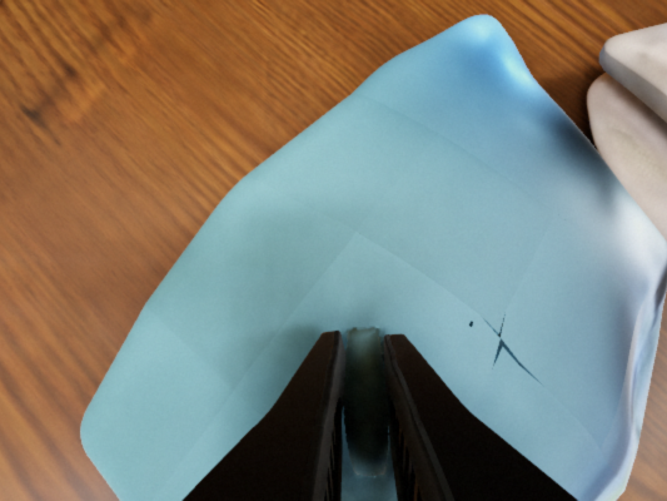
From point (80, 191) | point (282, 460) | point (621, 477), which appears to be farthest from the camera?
point (80, 191)

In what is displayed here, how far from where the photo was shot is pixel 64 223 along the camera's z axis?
0.187 meters

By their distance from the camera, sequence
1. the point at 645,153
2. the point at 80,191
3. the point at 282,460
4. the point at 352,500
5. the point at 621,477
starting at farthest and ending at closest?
1. the point at 80,191
2. the point at 645,153
3. the point at 621,477
4. the point at 352,500
5. the point at 282,460

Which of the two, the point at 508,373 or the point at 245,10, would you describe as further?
the point at 245,10

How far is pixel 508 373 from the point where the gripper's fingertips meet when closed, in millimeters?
41

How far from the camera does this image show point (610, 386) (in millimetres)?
120

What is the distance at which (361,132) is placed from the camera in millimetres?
145

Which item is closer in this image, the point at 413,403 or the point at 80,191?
the point at 413,403

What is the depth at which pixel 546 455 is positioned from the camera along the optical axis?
0.111 metres

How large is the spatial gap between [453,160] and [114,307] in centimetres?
15.4

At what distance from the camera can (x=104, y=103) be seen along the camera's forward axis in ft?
0.649

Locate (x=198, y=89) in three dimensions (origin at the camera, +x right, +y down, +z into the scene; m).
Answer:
(-0.066, -0.078, 0.197)

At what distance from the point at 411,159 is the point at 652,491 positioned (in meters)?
0.164

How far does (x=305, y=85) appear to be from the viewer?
0.195 m

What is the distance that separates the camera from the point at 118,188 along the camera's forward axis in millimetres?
189

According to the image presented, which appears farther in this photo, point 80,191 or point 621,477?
point 80,191

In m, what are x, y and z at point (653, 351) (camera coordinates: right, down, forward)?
(0.127, 0.040, 0.154)

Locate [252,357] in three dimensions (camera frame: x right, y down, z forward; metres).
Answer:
(-0.023, 0.030, 0.113)

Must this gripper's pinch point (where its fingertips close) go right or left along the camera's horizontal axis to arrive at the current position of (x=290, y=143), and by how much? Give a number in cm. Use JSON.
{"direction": "left", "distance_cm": 2.3}

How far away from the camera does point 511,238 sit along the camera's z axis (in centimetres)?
12.4

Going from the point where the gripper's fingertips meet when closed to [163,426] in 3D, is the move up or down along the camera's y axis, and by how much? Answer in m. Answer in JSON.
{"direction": "down", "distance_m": 0.025}

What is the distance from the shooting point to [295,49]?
199 millimetres

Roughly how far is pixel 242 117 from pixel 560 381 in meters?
0.169

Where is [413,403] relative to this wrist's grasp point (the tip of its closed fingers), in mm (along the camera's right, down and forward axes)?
(5, -2, -34)

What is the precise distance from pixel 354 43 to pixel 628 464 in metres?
0.208

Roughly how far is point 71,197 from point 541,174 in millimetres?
201

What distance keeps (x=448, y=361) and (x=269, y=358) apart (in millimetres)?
49
